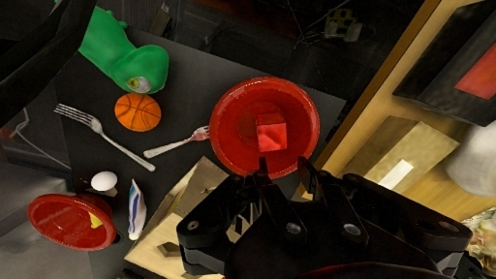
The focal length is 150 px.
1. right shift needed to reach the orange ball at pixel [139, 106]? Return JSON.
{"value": false}
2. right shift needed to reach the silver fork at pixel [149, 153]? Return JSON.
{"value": false}
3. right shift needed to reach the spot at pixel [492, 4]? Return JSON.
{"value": true}
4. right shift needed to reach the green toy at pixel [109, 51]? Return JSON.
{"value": false}
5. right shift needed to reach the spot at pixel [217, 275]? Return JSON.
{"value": false}
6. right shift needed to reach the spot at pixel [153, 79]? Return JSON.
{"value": false}
